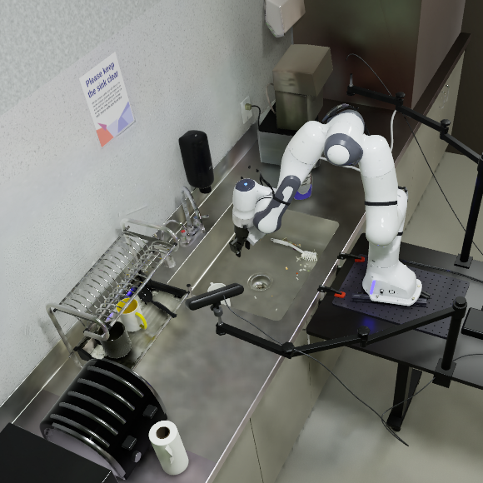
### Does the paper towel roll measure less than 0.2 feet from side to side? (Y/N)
N

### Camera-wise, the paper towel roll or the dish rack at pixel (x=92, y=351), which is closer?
paper towel roll

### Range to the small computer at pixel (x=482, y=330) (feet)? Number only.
7.0

